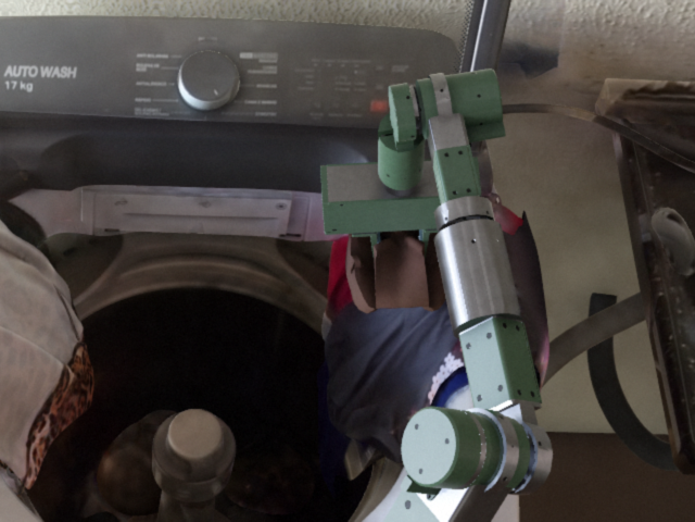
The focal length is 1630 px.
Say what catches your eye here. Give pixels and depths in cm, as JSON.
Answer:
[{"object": "pale rectangular strip", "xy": [115, 214], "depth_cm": 193.3}]

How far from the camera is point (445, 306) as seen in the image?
1.785 metres

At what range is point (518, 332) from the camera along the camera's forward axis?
1.373 metres

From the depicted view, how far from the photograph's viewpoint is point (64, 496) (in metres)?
2.319

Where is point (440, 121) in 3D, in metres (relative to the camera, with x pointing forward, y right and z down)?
(1.440, 0.082, -0.123)

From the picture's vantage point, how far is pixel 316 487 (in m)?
2.381

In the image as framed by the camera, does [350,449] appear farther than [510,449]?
Yes

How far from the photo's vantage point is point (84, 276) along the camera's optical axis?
201.0 centimetres

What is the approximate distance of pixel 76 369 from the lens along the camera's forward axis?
6.004 ft

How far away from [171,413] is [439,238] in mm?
964

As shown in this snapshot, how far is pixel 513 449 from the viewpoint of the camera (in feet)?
4.222

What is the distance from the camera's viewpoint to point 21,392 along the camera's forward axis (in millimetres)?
1755

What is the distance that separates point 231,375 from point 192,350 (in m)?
0.079

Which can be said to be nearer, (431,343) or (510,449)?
(510,449)

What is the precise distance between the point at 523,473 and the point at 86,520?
3.504 feet

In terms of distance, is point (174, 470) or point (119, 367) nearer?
point (174, 470)

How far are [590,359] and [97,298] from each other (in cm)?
87.0

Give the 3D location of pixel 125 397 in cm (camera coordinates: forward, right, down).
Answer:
(238.9, -32.6, 20.0)
